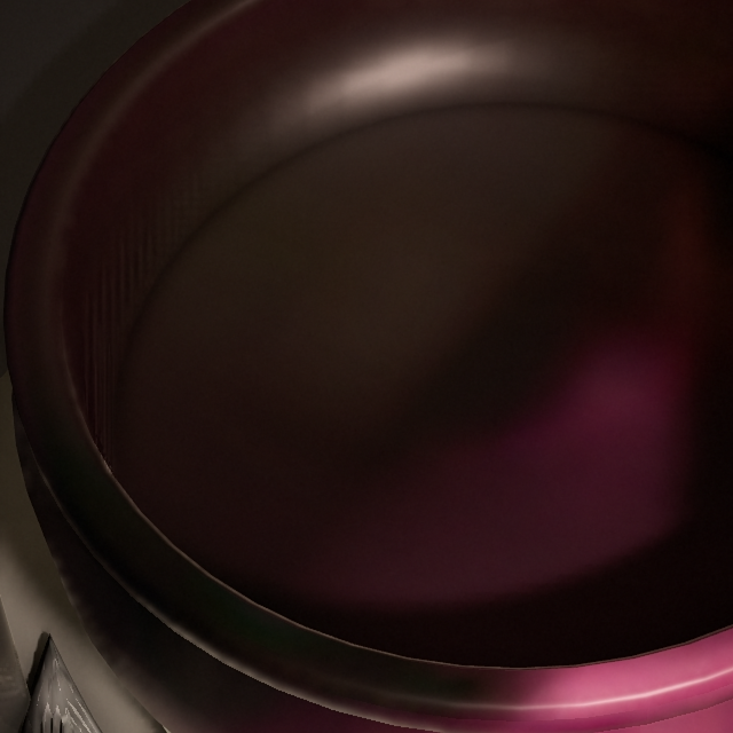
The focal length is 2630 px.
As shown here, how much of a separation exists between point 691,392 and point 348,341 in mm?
86

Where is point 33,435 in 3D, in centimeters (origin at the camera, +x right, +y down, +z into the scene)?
(-7.3, 1.5, 57.9)

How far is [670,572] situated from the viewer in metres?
0.617

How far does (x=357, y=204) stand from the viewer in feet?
2.250

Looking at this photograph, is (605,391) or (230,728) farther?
(605,391)

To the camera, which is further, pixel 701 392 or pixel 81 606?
pixel 701 392

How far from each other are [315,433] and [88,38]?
150 mm

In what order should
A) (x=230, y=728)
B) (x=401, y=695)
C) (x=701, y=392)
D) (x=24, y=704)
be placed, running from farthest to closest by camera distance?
(x=24, y=704)
(x=701, y=392)
(x=230, y=728)
(x=401, y=695)

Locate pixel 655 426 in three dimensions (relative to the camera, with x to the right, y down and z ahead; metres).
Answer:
(0.071, 0.015, 0.642)

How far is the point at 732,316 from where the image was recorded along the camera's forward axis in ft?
2.166

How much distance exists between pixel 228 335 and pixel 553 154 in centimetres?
10.2

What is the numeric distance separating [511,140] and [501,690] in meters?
0.204

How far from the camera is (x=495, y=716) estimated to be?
535 mm

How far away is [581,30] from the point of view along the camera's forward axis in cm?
68.2

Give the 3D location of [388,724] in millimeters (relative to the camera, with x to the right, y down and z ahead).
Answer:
(5, 75, 551)

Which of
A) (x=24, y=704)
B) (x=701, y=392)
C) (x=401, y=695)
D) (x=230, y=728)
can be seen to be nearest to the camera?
(x=401, y=695)

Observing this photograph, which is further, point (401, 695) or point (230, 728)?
point (230, 728)

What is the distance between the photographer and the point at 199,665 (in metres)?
0.567

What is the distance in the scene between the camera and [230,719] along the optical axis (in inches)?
22.43

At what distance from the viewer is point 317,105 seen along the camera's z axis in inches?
27.10

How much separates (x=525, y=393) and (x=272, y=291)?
0.234 feet

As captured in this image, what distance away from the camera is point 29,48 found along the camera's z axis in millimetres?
701

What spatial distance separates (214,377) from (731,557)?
13.6 centimetres
